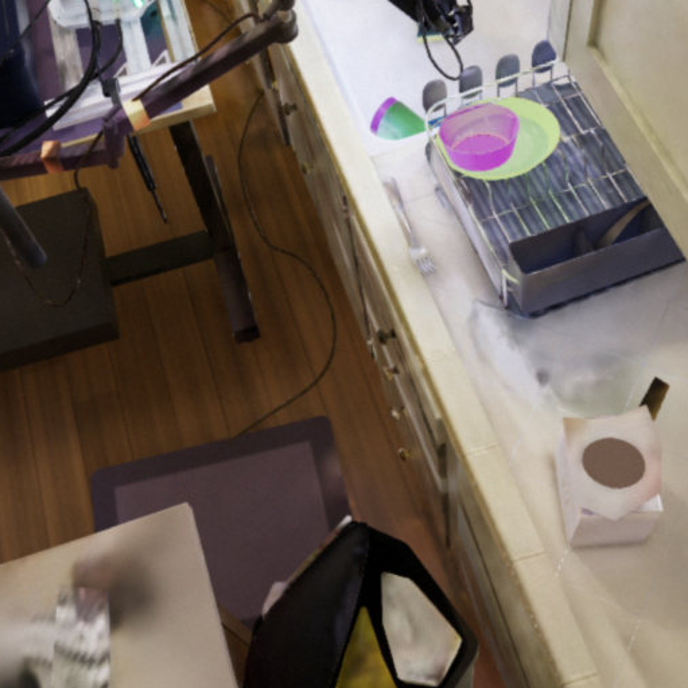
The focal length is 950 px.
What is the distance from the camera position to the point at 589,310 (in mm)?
1400

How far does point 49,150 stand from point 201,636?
647mm

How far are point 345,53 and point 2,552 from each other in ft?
4.72

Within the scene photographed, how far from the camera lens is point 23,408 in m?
2.47

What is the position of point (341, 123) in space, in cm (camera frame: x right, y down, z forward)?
(-0.5, -37.6, 160.7)

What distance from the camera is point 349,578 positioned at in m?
1.63

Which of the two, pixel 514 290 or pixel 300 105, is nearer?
pixel 514 290

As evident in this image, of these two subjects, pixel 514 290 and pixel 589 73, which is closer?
pixel 589 73

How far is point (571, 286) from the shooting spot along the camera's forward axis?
4.305ft

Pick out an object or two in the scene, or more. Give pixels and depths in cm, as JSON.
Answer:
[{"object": "white box", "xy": [613, 457], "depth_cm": 114.4}, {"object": "cutlery holder", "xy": [646, 248], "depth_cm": 129.5}, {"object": "waste bin", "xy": [379, 652], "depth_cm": 157.3}]

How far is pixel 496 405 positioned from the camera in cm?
134.4

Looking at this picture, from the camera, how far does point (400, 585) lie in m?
1.62

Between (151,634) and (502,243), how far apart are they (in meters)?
0.75

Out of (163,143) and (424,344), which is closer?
(424,344)

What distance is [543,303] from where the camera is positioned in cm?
132.8

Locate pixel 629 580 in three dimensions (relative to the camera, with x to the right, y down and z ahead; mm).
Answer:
(359, 298, 1217)

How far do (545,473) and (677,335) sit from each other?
0.28 metres

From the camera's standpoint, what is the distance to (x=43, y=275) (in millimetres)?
2381
